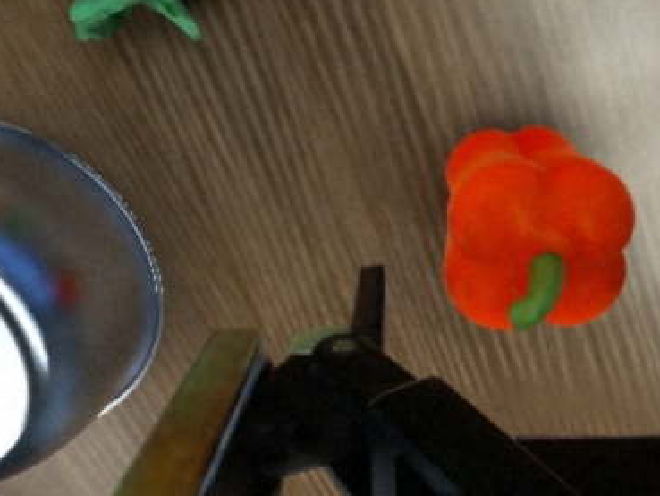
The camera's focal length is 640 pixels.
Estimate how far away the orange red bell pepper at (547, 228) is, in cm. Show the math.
True size ≈ 4.3 cm
Edges: (447, 225), (633, 232)
Size in pixels = √((633 - 447)² + (232 - 225)²) = 186 px
Distance from the camera = focal length · true size / size in pixels = 640 · 4.3 / 186 = 14.8 cm
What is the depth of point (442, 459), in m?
0.082
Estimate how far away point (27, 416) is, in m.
0.174
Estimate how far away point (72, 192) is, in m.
0.190
